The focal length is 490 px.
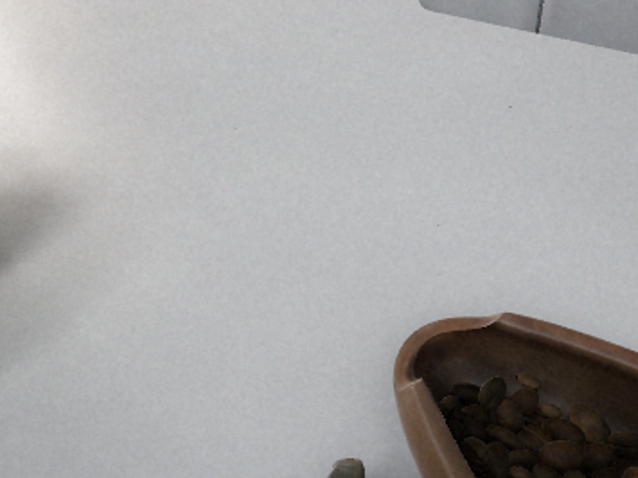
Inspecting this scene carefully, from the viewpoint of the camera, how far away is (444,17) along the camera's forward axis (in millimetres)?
413

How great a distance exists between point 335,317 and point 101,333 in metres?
0.087

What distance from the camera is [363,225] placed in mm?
213

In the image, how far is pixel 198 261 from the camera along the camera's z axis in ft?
0.693

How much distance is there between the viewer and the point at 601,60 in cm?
31.0

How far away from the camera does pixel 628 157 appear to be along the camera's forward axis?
8.81 inches

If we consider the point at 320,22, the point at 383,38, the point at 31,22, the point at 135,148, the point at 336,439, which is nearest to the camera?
the point at 336,439

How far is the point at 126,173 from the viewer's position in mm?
279

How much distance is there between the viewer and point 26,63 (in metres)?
0.452

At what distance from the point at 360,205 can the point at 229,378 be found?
0.331 ft

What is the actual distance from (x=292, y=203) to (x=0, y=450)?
5.57 inches

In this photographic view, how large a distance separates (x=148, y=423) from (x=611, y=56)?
1.122ft

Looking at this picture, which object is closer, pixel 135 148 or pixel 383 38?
pixel 135 148

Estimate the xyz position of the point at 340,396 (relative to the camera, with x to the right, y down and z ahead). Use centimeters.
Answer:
(0.7, 4.9, 14.9)

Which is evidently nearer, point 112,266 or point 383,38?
point 112,266

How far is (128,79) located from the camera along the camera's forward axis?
391mm

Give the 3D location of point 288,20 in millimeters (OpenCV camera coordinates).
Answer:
(-26, -195, 457)
